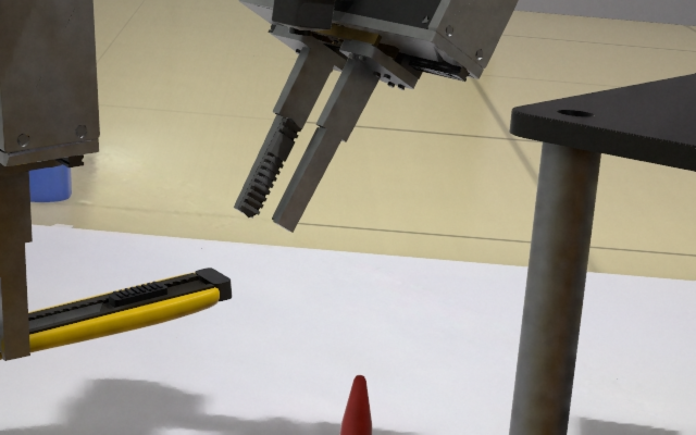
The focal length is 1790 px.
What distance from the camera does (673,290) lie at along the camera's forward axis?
5.529ft

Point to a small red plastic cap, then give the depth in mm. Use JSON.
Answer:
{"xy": [356, 402], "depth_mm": 852}

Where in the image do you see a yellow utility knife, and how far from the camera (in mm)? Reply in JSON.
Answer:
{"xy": [92, 315], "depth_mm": 853}

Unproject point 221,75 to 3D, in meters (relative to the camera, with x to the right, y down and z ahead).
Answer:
(-0.195, -0.218, 2.761)

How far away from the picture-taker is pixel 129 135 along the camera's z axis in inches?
87.43

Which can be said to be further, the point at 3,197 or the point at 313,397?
the point at 313,397

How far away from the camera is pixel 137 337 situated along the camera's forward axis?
139.2cm

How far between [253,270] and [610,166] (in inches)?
31.86

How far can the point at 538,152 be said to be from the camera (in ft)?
7.73

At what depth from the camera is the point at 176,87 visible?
261.1 cm

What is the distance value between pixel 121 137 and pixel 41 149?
1.47 metres

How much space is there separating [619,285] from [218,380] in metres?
0.52

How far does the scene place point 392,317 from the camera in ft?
4.96

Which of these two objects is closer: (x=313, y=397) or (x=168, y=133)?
(x=313, y=397)

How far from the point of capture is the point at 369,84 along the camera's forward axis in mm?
941

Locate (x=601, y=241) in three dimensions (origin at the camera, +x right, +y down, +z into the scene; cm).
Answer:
(26.6, 2.6, 187.9)

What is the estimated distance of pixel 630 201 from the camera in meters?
2.10

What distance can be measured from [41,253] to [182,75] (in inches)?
44.98

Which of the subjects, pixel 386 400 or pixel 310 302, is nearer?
pixel 386 400
